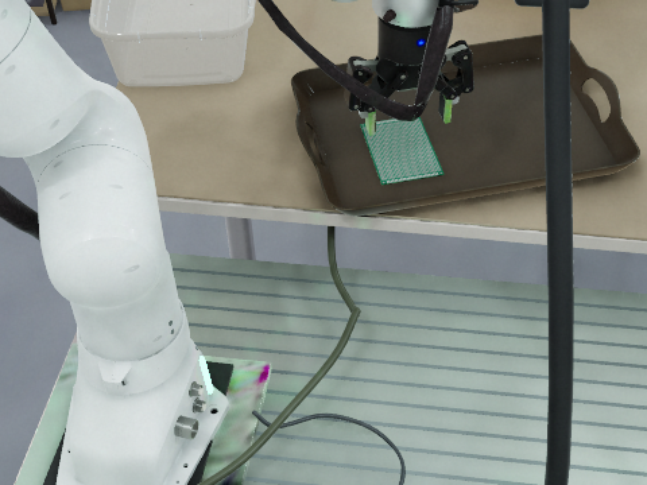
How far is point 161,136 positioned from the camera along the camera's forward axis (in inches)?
55.22

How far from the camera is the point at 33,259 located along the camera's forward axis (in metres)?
2.57

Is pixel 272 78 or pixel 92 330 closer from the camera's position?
pixel 92 330

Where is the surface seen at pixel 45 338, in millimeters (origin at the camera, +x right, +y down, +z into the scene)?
(-620, 215, 2392)

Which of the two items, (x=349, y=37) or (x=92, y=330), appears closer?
(x=92, y=330)

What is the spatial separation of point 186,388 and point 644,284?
5.081 feet

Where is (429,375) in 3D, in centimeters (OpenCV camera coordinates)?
(12.7, 16.0, 128.7)

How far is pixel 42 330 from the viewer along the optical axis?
7.904 feet

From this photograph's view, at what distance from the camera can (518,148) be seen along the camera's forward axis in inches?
53.44

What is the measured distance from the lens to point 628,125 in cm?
138.7

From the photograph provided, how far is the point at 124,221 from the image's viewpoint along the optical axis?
931 mm

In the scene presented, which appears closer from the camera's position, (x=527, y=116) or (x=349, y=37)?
(x=527, y=116)

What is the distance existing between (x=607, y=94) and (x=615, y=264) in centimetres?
117.9

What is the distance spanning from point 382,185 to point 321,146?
0.346 ft

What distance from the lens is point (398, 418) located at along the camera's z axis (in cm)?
124.5

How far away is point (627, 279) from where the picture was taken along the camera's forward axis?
2.46 m

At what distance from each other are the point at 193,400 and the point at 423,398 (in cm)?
27.2
